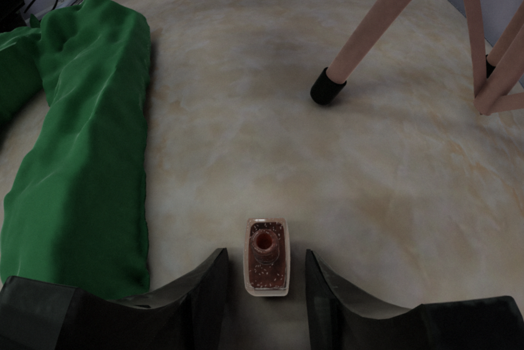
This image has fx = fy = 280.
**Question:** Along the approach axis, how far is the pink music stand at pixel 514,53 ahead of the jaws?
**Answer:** About 74 mm.

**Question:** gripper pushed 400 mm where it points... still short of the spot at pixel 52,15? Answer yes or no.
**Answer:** no

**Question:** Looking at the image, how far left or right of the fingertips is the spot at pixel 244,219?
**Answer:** Probably 15 mm to the left.

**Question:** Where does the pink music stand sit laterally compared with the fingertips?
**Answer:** 161 mm to the right to line up with the pink music stand.

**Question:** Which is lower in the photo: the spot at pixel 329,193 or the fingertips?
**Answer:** In the photo, the fingertips appear lower than the spot at pixel 329,193.

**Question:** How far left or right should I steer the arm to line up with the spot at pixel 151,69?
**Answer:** Roughly 121 mm to the left for the spot at pixel 151,69.

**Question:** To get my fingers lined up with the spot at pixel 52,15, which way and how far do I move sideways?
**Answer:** Roughly 226 mm to the left.

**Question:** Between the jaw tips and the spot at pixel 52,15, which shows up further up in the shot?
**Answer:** The spot at pixel 52,15 is further up in the shot.

